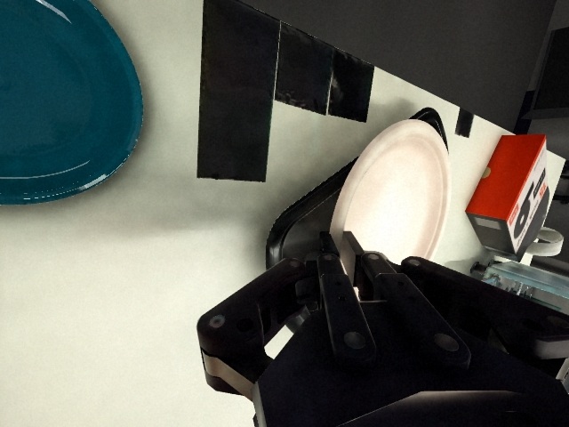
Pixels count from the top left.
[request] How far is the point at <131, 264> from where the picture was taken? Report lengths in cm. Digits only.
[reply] 14.2
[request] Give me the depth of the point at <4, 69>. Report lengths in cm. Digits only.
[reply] 9.7
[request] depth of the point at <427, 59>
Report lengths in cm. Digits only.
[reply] 150.9
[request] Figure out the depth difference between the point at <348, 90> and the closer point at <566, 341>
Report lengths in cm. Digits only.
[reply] 13.1
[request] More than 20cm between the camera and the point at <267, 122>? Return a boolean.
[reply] False
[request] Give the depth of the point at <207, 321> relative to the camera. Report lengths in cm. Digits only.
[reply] 8.3
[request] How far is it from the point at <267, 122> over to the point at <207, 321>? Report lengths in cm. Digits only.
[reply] 13.5
